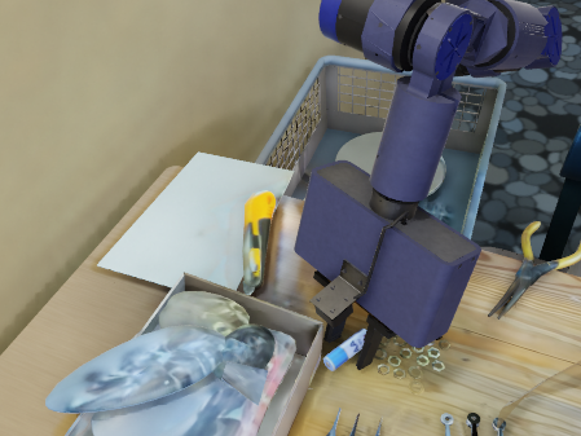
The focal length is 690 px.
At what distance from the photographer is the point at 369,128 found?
1.392 meters

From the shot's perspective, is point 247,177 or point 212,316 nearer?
point 212,316

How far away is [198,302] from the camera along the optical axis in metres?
0.622

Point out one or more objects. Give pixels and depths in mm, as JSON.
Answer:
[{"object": "yellow handled pliers", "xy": [532, 274], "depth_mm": 692}, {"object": "light blue mesh basket", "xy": [324, 150], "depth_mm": 1368}]

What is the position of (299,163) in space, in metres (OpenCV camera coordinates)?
(0.017, -0.102, 1.283)

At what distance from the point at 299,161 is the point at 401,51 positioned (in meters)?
0.815

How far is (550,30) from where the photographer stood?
0.741m

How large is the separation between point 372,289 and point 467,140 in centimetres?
86.0

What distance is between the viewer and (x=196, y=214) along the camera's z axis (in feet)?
2.544

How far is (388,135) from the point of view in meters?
0.500

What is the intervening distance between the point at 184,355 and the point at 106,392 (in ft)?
0.223

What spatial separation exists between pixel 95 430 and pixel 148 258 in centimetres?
22.3

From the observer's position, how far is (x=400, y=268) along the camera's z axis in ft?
1.723

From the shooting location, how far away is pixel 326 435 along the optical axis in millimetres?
571

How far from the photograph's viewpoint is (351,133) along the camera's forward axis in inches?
55.39

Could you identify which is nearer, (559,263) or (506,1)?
(506,1)

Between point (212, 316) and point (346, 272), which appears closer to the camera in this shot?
point (346, 272)

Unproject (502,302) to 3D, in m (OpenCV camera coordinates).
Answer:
(0.205, 0.081, 0.669)
